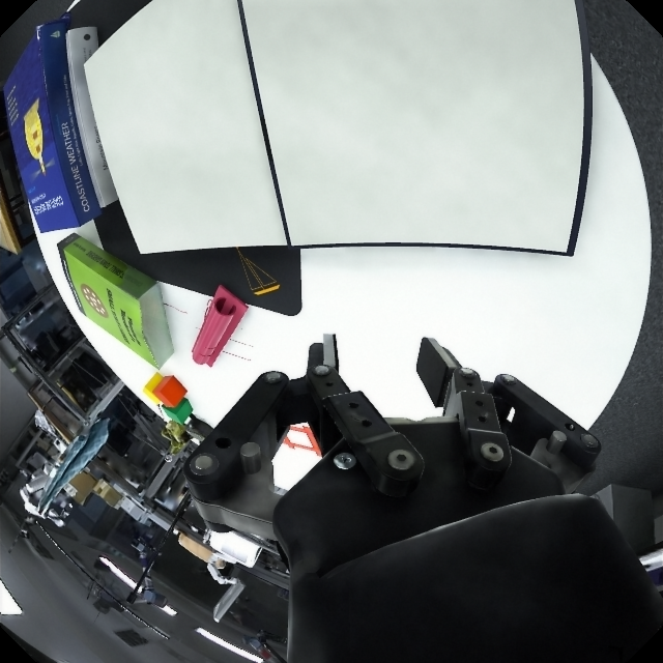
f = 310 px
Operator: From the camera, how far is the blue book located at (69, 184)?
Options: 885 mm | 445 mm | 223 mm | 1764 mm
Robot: 223 mm
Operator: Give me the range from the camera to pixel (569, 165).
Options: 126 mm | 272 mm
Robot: 126 mm
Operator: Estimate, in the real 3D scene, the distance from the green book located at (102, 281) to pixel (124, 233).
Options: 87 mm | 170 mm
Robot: 87 mm
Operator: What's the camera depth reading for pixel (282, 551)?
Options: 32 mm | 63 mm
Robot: 63 mm
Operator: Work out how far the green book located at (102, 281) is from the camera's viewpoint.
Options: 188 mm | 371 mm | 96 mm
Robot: 371 mm
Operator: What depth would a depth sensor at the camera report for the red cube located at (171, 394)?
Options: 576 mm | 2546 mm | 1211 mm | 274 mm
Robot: 576 mm
